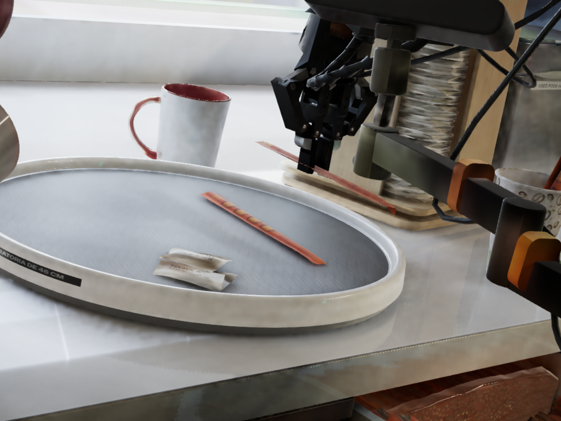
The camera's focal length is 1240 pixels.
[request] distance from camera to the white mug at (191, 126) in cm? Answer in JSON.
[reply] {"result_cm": 151}
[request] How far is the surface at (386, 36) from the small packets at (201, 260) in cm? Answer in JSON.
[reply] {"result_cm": 29}
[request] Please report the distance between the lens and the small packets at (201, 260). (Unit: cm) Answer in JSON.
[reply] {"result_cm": 115}
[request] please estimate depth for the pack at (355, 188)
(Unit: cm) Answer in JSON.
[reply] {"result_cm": 125}
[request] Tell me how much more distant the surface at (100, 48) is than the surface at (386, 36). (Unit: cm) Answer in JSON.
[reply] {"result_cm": 106}
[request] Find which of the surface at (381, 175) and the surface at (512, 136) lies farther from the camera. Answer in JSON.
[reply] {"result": "surface at (512, 136)"}
